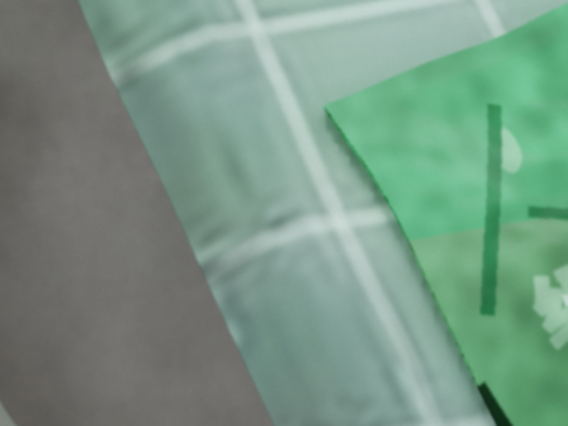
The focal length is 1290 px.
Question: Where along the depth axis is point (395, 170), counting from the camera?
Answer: Approx. 0.222 meters

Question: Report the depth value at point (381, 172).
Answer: Approx. 0.221 meters

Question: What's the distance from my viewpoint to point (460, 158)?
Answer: Approx. 0.225 meters

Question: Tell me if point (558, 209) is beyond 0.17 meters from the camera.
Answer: Yes

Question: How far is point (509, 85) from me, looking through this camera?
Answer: Approx. 0.235 meters

